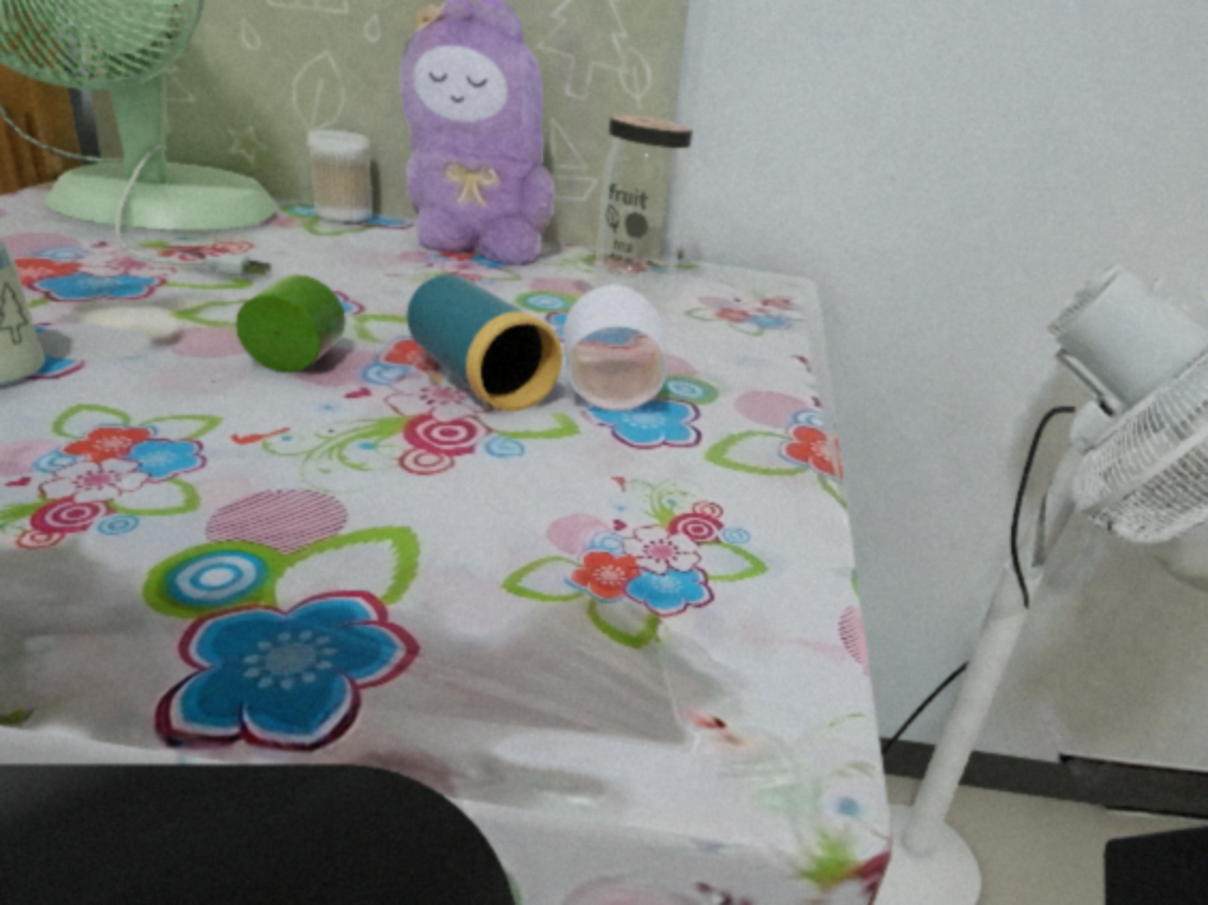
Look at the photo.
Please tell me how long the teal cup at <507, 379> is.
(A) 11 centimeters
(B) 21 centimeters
A
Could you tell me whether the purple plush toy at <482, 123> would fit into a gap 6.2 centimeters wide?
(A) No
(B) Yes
A
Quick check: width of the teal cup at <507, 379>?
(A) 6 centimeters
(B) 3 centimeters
A
